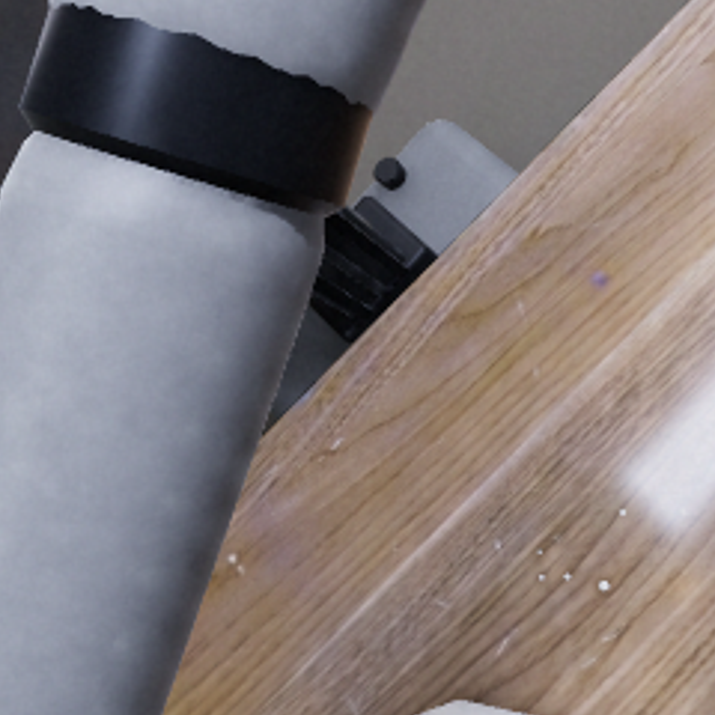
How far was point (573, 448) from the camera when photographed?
19.09 inches

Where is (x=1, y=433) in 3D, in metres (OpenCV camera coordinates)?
(-0.060, 0.012, 0.171)

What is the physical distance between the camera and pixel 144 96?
0.158 metres

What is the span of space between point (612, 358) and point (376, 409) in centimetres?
13.1

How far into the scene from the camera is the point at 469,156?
128.4 cm

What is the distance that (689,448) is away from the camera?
46.2 centimetres

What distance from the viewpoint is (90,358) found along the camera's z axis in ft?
0.546

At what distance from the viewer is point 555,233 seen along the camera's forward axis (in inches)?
20.12

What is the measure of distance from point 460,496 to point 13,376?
14.14 inches

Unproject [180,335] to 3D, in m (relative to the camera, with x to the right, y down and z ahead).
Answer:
(-0.030, -0.004, 0.168)

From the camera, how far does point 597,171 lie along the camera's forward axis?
0.508m

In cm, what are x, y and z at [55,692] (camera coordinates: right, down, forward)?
(-5.1, 5.7, 17.9)

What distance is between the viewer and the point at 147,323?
0.166 meters

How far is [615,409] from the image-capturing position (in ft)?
1.575

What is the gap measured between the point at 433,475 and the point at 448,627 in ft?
0.244

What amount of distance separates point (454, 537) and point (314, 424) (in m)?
0.102
